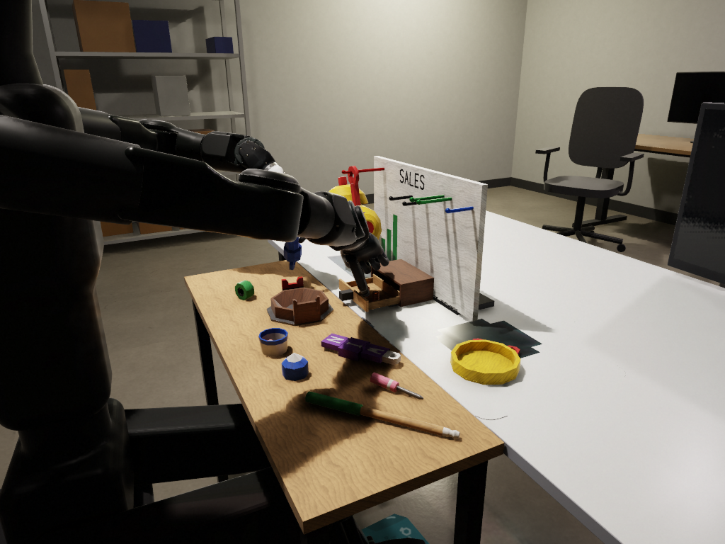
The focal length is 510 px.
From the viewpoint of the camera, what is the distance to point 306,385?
2.528 ft

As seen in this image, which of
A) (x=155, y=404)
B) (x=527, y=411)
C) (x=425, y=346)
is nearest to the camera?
(x=527, y=411)

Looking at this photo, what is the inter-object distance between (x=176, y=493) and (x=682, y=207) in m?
1.58

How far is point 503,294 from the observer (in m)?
1.09

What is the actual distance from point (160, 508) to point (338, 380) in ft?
1.11

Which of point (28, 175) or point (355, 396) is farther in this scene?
point (355, 396)

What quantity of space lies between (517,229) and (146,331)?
6.350 feet

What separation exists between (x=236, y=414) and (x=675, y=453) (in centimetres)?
76.5

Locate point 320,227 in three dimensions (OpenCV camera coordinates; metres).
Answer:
(-0.061, -0.065, 0.739)

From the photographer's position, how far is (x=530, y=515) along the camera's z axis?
1484 millimetres

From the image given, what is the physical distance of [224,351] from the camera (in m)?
0.87

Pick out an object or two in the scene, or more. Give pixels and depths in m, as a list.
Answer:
- round yellow dish (477, 359): 0.831 m
- cap (296, 363): 0.780 m
- purple lettered bar (371, 352): 0.830 m
- cup (265, 345): 0.845 m
- stick (435, 428): 0.657 m
- brown octagonal holder (311, 302): 0.951 m

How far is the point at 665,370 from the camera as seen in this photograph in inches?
31.56

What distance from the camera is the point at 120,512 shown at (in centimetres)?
77.3

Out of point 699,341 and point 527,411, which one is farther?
point 699,341

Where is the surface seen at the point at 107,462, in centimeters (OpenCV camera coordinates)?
(-38.3, 28.6, 76.8)

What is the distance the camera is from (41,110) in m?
0.60

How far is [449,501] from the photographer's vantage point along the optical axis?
5.042 ft
